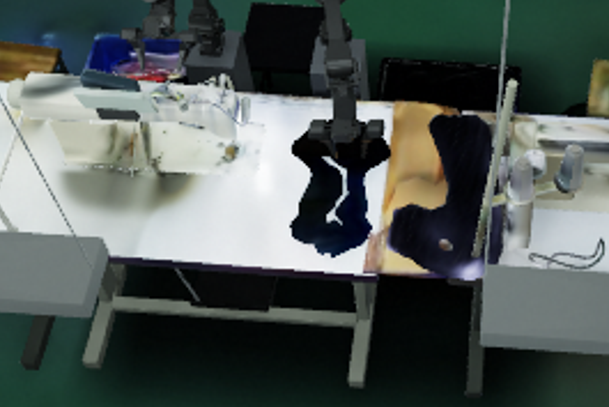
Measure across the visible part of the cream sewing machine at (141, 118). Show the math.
True span ~ 61.5 cm
Opposite edges: (23, 111), (266, 127)
Apparent span = sqrt((266 - 23)**2 + (127 - 111)**2) = 244 px
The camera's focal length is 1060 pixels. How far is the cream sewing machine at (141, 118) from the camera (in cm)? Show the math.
Depth = focal length * true span / apparent span = 1060 * 61.5 / 244 = 267.2 cm
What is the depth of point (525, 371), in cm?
330.9
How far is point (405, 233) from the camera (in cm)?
269.9
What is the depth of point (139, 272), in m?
3.477
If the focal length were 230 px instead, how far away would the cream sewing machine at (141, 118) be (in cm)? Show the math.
Depth = focal length * true span / apparent span = 230 * 61.5 / 244 = 58.0 cm
